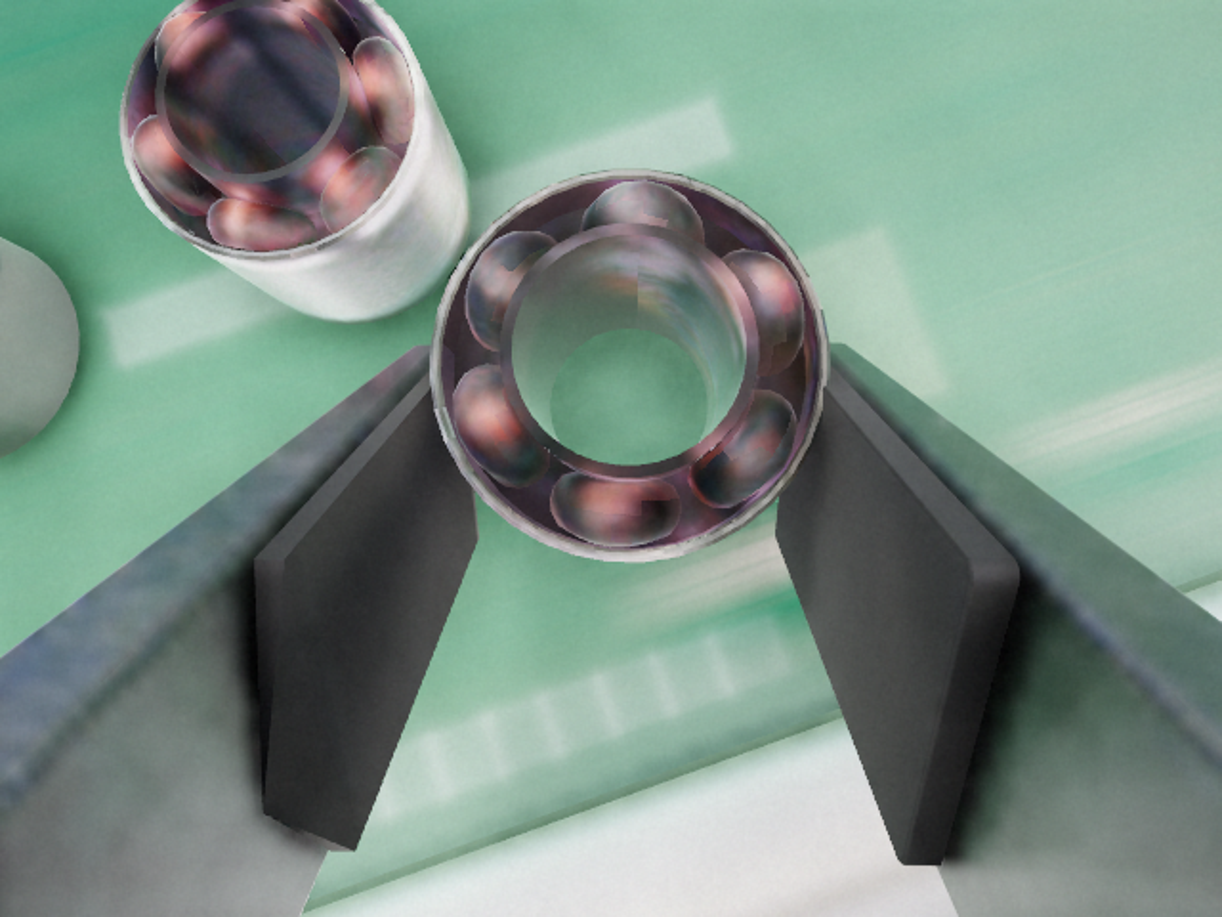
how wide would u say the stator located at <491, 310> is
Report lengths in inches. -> Around 1.8 in
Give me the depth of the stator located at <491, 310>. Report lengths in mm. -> Around 77 mm
